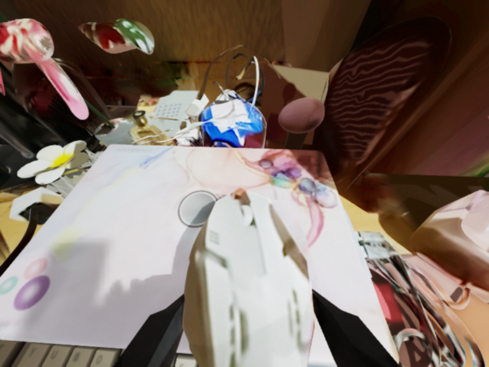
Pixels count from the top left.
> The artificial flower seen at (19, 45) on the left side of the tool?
Yes.
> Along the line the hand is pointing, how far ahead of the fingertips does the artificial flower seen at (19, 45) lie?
About 37 millimeters, forward only.
